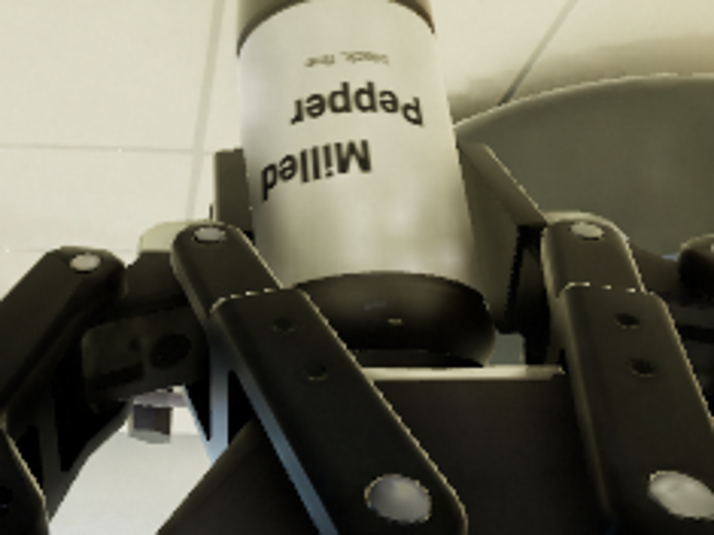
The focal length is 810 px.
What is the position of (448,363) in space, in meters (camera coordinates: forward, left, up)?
(0.134, -0.013, -0.014)

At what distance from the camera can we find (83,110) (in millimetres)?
274

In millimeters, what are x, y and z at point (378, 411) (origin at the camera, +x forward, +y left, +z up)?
(86, -2, -14)

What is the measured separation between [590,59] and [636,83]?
0.017m

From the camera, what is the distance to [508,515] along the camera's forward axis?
0.086m

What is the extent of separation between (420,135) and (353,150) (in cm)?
1.4

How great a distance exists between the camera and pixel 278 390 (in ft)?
0.286

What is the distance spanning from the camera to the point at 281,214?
144 millimetres

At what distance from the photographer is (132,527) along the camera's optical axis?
0.708 meters

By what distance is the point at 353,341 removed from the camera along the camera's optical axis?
0.133 metres

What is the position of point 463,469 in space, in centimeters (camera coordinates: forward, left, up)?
(9.1, -1.0, -2.0)

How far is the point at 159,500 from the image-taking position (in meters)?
0.723

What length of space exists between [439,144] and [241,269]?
0.056 meters

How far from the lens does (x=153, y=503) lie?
72.0 cm

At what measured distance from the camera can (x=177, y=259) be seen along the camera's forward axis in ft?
0.384
